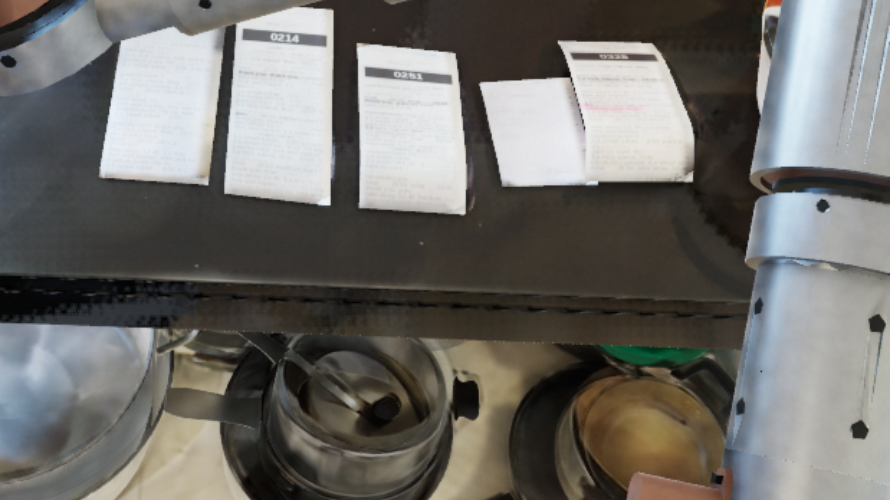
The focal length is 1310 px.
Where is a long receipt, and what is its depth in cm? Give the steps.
Position in the image: (285, 117)
Edge pixels: (231, 103), (331, 106)
Apparent size = √((331 − 231)² + (106 − 103)²) = 100 px
Actual size ≈ 7.7 cm
Distance from the camera = focal length × actual size ÷ apparent size = 1310 × 7.7 ÷ 100 = 100.9 cm
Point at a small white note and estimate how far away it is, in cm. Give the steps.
Position in the image: (554, 142)
Edge pixels: (493, 143), (582, 123)
Apparent size = √((582 − 493)² + (143 − 123)²) = 91 px
Actual size ≈ 7.4 cm
Distance from the camera = focal length × actual size ÷ apparent size = 1310 × 7.4 ÷ 91 = 106.5 cm
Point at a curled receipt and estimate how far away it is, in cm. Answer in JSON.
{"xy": [620, 138], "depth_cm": 98.5}
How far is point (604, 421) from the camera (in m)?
1.722
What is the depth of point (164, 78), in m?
1.017
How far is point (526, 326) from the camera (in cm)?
97.6
